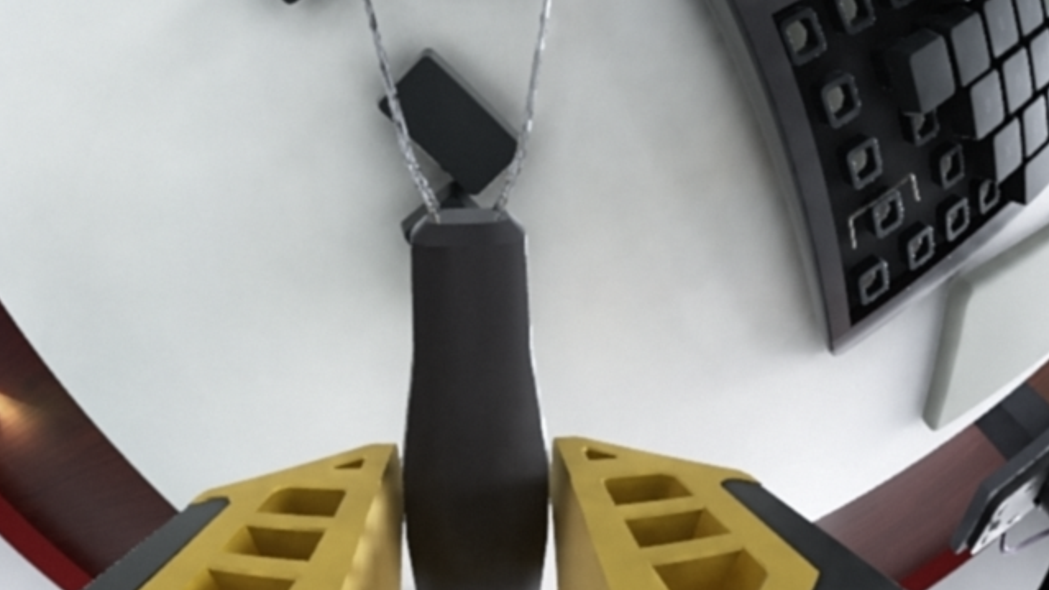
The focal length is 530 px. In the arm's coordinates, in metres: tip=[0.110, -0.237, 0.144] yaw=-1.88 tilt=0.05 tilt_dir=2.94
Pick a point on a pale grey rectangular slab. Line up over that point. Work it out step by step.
Pale grey rectangular slab: at (1008, 311)
Where the gripper would land: (471, 317)
Offset right in the picture ≈ 0.213 m
Offset up in the picture ≈ -0.007 m
Picture right, in the arm's axes = (cos(yaw), sin(yaw)) = (cos(-1.88), sin(-1.88)) = (-0.304, -0.953)
Picture up, in the arm's axes = (-sin(yaw), cos(yaw)) = (0.953, -0.304)
Move = offset right × picture right + offset up × picture up = 0.213 × (-0.304, -0.953) + (-0.007) × (0.953, -0.304) = (-0.071, -0.201) m
Goal = tip + move = (0.110, -0.237) + (-0.071, -0.201) = (0.039, -0.438) m
Length of the move = √((-0.071)² + (-0.201)²) = 0.213 m
Lined up before moving (within 0.02 m)? 0.213 ≥ 0.02, so no
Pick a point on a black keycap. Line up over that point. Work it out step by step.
Black keycap: at (908, 58)
Where the gripper would land: (471, 317)
Offset right in the picture ≈ 0.104 m
Offset up in the picture ≈ 0.074 m
Picture right, in the arm's axes = (cos(yaw), sin(yaw)) = (cos(-1.88), sin(-1.88)) = (-0.304, -0.953)
Picture up, in the arm's axes = (-sin(yaw), cos(yaw)) = (0.953, -0.304)
Move = offset right × picture right + offset up × picture up = 0.104 × (-0.304, -0.953) + 0.074 × (0.953, -0.304) = (0.039, -0.122) m
Goal = tip + move = (0.110, -0.237) + (0.039, -0.122) = (0.149, -0.359) m
Length of the move = √(0.039² + (-0.122)²) = 0.128 m
Lined up before moving (within 0.02 m)? 0.128 ≥ 0.02, so no
